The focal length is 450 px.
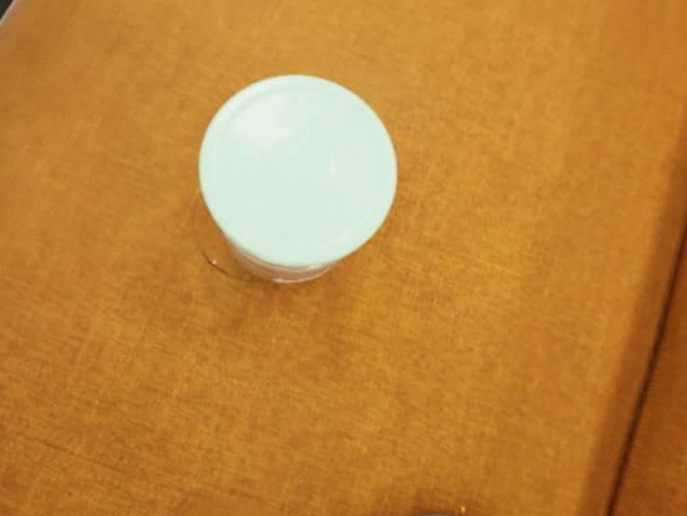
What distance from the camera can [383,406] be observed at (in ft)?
0.944

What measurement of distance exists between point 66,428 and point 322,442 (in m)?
0.149

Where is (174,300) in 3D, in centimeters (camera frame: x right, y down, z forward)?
(-10.5, 2.6, 27.7)

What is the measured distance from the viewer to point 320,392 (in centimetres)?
28.3

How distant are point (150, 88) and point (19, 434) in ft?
0.735

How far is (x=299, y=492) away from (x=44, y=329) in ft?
0.592

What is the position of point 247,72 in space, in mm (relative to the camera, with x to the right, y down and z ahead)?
(-67, -129, 303)

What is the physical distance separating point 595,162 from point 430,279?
158 mm

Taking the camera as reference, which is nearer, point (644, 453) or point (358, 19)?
point (644, 453)

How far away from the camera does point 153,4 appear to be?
30.3cm

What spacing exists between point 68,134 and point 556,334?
353 millimetres

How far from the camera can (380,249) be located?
11.95 inches

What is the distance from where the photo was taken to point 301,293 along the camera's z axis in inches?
11.46

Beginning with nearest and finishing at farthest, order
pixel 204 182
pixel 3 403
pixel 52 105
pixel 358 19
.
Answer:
pixel 204 182
pixel 3 403
pixel 52 105
pixel 358 19

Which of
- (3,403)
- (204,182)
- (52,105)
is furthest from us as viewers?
(52,105)

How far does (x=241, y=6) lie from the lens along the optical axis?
1.014 feet

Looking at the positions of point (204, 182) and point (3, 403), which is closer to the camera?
point (204, 182)

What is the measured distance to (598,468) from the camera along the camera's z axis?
31.2cm

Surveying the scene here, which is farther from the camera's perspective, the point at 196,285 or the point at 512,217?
the point at 512,217

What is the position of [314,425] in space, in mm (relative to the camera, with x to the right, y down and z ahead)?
(-18, 102, 280)

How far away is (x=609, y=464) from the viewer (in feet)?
1.031

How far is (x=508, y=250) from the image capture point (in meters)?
0.317

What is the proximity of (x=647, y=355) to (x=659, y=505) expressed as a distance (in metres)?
0.101
